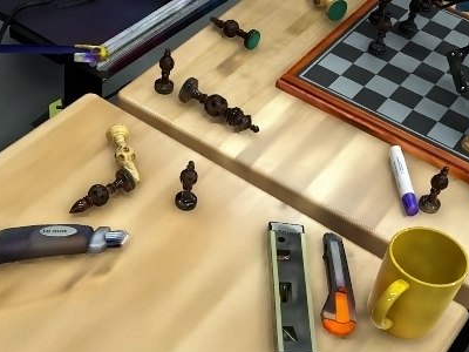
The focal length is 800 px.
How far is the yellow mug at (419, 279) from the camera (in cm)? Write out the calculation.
Physical size ≈ 12.7 cm
Edges: (396, 337), (439, 231)
Size in the image = √((439 - 396)² + (337 - 231)²) = 114 px
Distance from the camera = focal length × physical size / size in the image = 800 × 12.7 / 114 = 89.1 cm
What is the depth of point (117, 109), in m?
1.118
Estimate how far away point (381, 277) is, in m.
0.877
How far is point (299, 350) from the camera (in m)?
0.864
